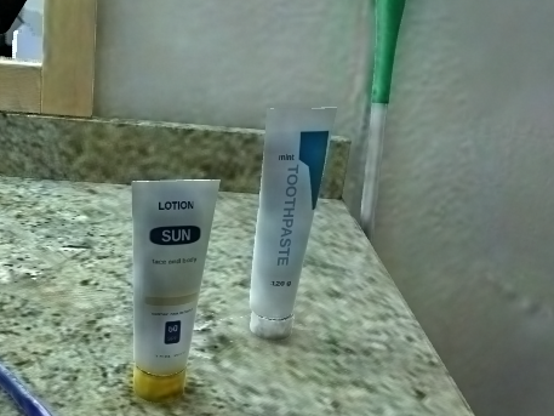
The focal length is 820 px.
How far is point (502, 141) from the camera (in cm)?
102.5
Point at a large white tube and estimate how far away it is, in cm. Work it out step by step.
Pixel: (163, 311)
Opposite edges: (175, 180), (178, 372)
Size in pixels = √((178 - 175)² + (372 - 180)²) = 192 px
Physical size ≈ 13.8 cm
Depth = focal length · physical size / size in pixels = 820 · 13.8 / 192 = 58.9 cm
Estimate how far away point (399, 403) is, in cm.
61.4
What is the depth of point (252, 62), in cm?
97.1
